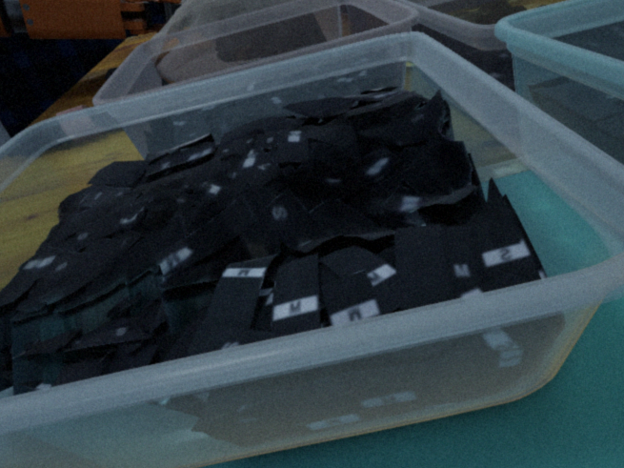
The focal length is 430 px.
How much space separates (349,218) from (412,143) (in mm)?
39

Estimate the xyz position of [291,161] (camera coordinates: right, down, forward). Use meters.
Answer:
(-0.007, -0.025, 0.148)

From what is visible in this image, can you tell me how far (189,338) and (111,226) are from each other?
6.6 centimetres

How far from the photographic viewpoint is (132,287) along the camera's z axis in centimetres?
12.4

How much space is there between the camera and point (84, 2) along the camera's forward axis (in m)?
0.39

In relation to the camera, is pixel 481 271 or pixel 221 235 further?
pixel 221 235

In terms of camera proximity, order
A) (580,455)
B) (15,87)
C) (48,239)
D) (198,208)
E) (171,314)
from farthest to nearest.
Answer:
(15,87), (48,239), (198,208), (171,314), (580,455)

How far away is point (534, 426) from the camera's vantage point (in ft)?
0.30

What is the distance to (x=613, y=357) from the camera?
0.10 metres

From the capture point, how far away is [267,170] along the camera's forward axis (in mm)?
147

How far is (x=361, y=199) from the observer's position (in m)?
0.13

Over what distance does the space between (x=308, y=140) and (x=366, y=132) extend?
0.02 metres

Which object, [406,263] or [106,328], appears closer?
[406,263]

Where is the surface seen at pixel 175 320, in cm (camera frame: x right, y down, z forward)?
(-3.6, 2.3, 11.3)

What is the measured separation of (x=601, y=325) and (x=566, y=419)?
3.0 centimetres

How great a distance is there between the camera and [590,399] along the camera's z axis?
93 mm

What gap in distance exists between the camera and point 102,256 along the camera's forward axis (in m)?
0.14

